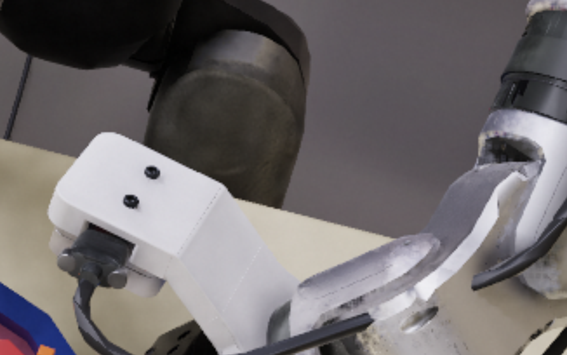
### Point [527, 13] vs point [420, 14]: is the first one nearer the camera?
Yes

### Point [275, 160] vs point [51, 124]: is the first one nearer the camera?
Yes

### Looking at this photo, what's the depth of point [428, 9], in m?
1.99 m

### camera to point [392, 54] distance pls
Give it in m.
1.94 m

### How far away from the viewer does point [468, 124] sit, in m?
1.91 m

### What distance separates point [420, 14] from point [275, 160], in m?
0.96 m

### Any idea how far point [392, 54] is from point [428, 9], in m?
0.08 m

